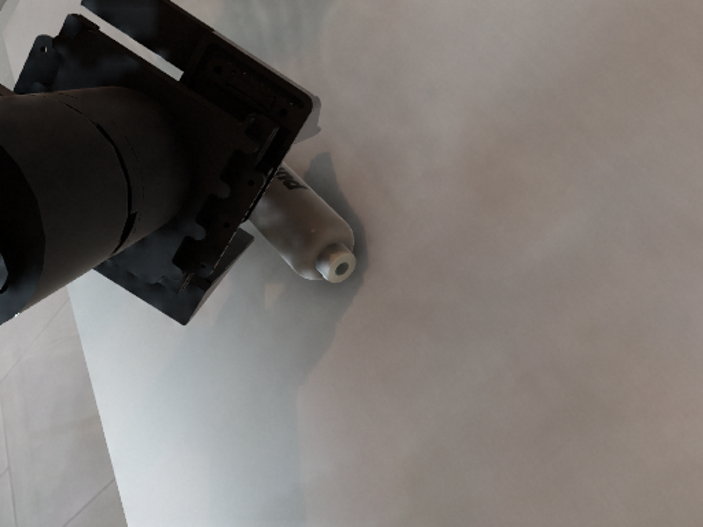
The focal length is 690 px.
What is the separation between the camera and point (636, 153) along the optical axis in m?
0.256

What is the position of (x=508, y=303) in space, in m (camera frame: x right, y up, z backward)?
(0.063, -0.016, -0.278)

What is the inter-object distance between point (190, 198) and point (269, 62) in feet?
0.572

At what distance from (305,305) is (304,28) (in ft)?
0.532

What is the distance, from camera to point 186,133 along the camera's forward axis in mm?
257

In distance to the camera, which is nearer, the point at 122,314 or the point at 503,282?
the point at 503,282

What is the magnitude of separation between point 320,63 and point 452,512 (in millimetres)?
241

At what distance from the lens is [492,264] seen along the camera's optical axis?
287mm

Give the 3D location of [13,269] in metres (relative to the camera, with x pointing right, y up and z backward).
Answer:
(-0.081, -0.001, -0.165)

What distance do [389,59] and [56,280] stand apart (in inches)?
8.69

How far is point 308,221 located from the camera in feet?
1.044

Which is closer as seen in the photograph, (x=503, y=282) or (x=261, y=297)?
(x=503, y=282)

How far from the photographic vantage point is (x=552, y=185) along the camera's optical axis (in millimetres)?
275

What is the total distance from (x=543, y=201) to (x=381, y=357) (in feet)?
0.329

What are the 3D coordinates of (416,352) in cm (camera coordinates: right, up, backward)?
(2.9, -3.9, -30.3)

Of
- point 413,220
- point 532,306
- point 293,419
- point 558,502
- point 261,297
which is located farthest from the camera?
point 261,297

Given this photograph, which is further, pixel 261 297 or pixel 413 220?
pixel 261 297

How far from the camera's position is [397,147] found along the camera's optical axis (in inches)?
13.09

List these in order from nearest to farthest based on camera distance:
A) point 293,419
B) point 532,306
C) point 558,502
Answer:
point 558,502 < point 532,306 < point 293,419

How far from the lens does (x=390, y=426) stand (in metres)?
0.304

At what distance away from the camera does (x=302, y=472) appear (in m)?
0.333

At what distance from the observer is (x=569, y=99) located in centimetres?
27.8

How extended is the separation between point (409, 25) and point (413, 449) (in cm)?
20.3
